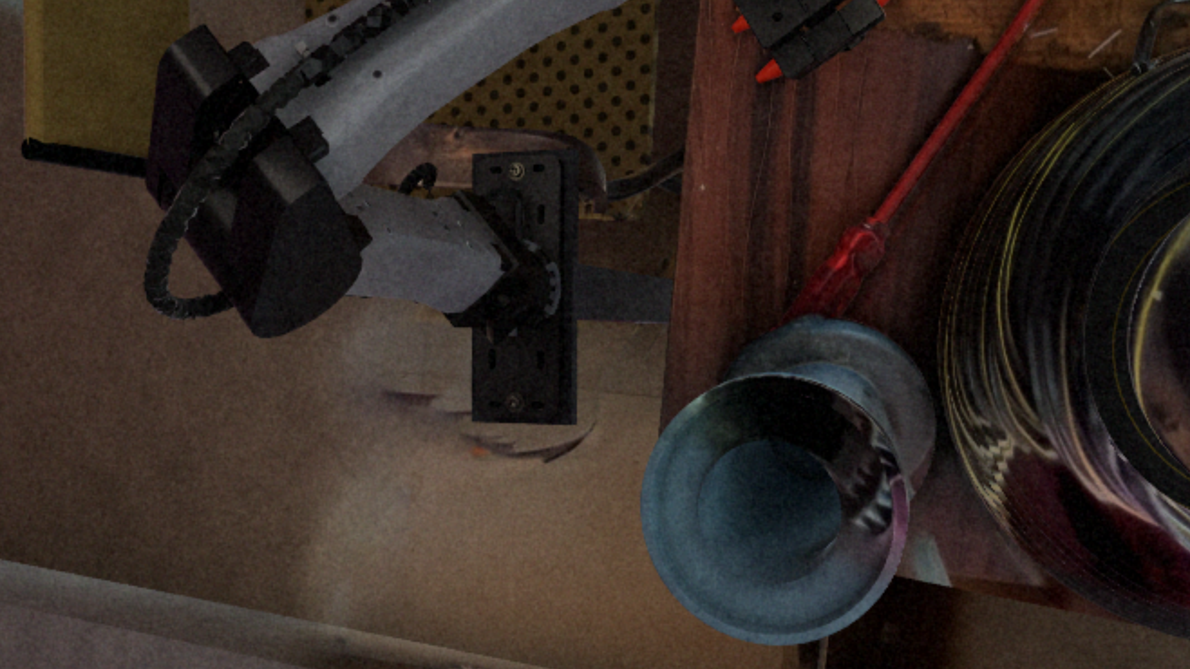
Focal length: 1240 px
1. Can I get the width of the blue-grey spool at 827,478?
5.6 inches
2. What depth does the camera see the long red screwdriver at?
33.1 inches
